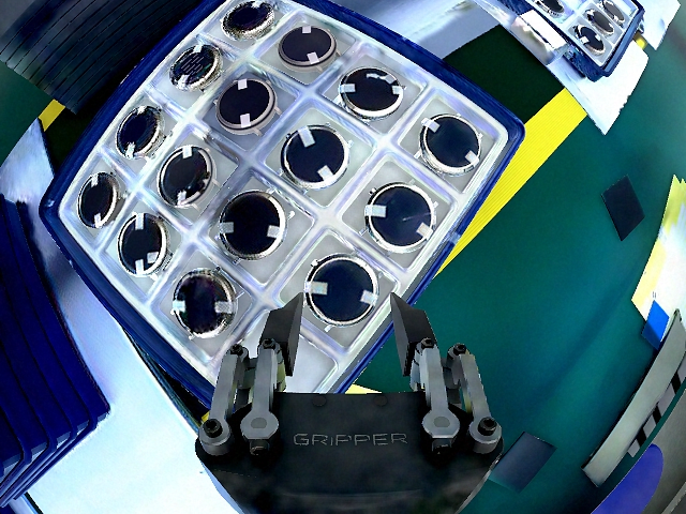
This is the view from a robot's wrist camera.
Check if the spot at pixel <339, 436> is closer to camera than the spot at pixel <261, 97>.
Yes
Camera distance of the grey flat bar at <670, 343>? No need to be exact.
Approx. 24 centimeters
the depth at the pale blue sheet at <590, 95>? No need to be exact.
Approx. 27 centimeters
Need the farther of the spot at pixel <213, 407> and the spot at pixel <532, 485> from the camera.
The spot at pixel <532, 485>
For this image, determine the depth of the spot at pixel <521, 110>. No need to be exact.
Approx. 27 centimeters
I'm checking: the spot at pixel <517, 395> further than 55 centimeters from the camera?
No
